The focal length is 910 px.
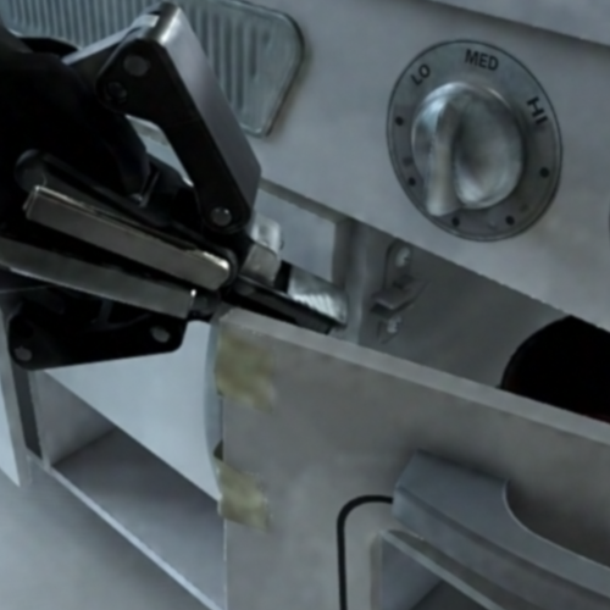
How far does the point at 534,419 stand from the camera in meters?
0.233

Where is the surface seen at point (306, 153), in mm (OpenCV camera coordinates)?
(1, -52, 313)

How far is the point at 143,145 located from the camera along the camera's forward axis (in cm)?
26.3

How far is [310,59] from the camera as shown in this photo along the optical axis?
295 mm

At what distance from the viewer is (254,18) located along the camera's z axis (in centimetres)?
30.3

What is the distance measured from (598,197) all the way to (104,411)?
1.070 ft

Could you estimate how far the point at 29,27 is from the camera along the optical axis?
39.5 centimetres

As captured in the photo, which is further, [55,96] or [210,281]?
[210,281]

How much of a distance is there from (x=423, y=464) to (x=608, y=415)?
0.700 ft

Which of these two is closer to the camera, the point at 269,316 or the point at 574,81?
the point at 574,81

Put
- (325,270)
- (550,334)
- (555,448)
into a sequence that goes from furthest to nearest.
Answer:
(550,334)
(325,270)
(555,448)

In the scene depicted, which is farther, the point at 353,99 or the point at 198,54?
the point at 353,99

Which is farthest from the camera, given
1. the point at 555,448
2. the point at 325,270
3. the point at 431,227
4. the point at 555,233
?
the point at 325,270

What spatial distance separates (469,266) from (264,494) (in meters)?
0.098

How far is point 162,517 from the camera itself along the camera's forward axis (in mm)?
571

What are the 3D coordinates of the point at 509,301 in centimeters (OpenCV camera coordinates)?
(9.8, -0.1, 44.2)

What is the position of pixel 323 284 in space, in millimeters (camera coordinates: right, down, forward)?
(6, -6, 288)

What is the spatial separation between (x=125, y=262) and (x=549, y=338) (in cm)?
21.6

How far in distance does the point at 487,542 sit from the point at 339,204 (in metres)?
0.132

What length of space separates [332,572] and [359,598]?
1.2cm

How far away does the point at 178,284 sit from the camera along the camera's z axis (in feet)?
0.882

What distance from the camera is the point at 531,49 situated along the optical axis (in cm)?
24.3

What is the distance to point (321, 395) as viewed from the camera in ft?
0.853
